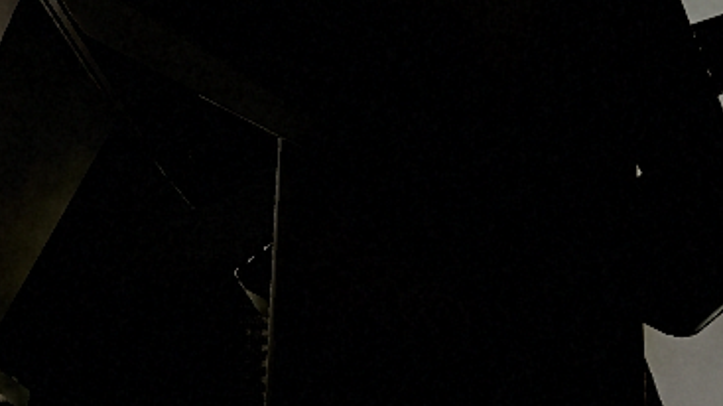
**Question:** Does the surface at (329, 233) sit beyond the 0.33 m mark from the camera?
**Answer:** nope

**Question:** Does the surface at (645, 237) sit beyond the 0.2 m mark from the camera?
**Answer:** nope

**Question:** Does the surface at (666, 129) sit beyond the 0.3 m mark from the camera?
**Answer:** nope

